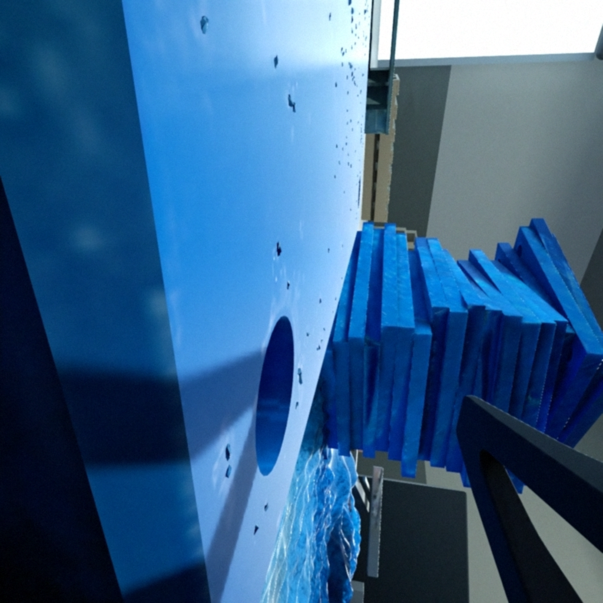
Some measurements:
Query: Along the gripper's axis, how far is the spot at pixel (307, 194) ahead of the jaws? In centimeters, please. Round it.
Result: 3 centimeters from the fingertips.
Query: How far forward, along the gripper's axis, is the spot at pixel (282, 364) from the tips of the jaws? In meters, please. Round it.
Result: The spot at pixel (282, 364) is 0.01 meters ahead.
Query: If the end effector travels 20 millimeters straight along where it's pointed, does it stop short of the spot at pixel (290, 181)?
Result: no
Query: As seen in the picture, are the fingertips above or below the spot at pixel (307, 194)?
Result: In the picture, the fingertips are below the spot at pixel (307, 194).
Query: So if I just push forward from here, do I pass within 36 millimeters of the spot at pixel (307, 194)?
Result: no
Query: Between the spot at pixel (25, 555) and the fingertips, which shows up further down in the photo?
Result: In the photo, the spot at pixel (25, 555) appears further down.
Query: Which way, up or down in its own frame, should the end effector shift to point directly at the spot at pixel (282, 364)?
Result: You'd move up.
